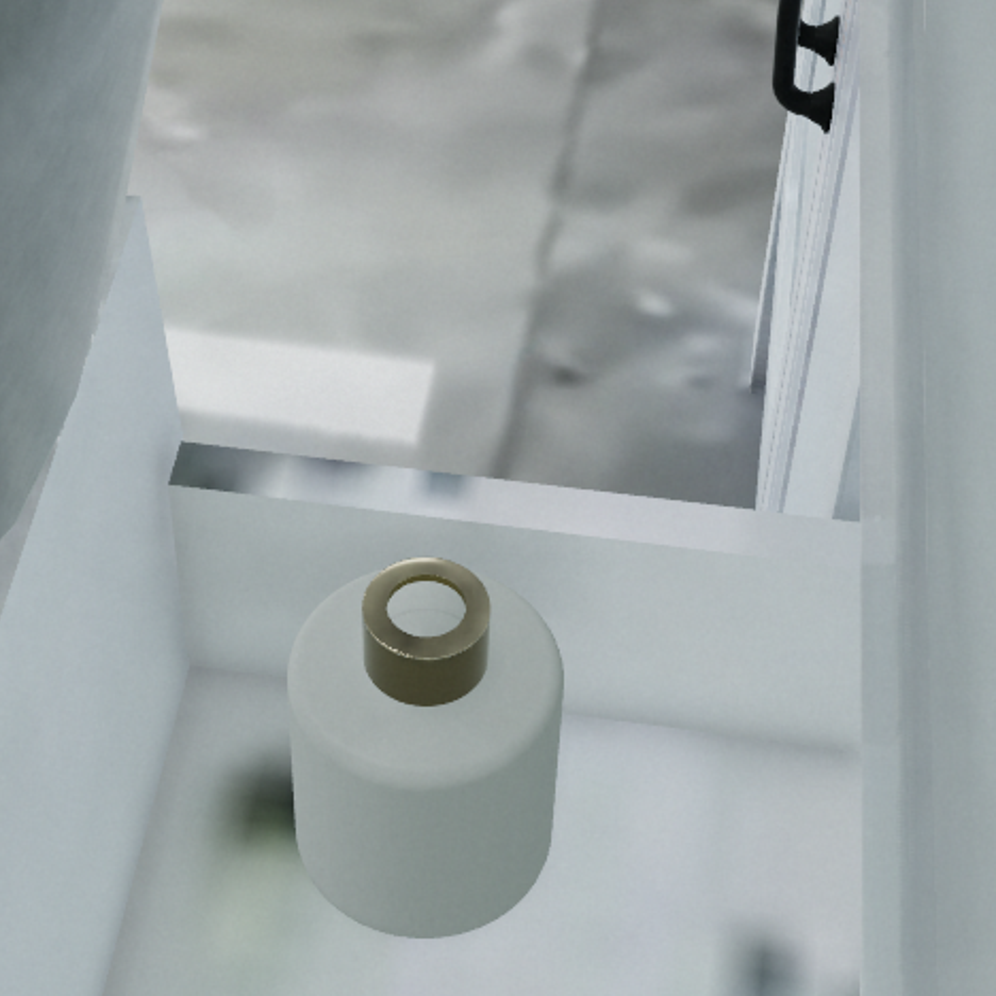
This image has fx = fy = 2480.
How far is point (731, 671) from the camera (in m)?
0.642
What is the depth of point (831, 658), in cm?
63.1
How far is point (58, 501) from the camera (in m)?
0.539
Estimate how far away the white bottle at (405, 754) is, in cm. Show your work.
Physical span ≈ 6.3 cm
Edges: (291, 754), (557, 754)
Span in the image = 557 - 291 = 266 px
Distance from the camera = focal length × physical span / span in the image = 2480 × 6.3 / 266 = 58.7 cm
